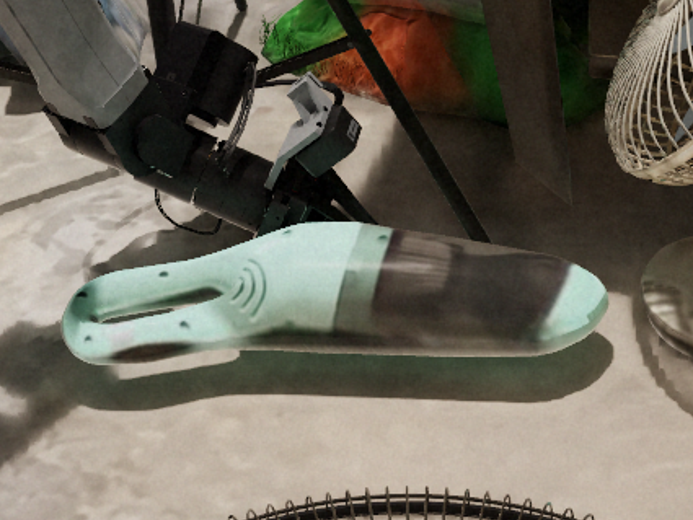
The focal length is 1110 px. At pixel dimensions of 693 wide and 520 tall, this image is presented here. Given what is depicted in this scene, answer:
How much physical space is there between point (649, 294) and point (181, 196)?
0.35 m

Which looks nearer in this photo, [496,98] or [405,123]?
[405,123]

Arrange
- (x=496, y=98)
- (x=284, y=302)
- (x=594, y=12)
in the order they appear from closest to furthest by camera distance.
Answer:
(x=284, y=302)
(x=594, y=12)
(x=496, y=98)

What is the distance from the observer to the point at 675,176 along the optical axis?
2.182 feet

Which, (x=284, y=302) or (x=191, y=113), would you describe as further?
(x=191, y=113)

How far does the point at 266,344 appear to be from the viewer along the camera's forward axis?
0.75 metres

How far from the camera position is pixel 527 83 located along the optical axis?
2.848ft

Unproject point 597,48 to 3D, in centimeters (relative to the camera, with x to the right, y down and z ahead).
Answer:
(19.5, -16.5, 87.3)

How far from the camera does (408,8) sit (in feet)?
3.61

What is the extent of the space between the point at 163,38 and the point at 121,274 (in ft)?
0.83

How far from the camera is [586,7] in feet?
3.50

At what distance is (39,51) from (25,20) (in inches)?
1.11

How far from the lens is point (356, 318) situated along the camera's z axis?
72.9 centimetres

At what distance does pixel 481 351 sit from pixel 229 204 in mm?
230

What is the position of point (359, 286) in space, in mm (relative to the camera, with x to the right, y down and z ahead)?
(8, 17, 724)

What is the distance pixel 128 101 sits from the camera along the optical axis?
74.9 centimetres

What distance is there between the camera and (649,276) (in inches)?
32.30
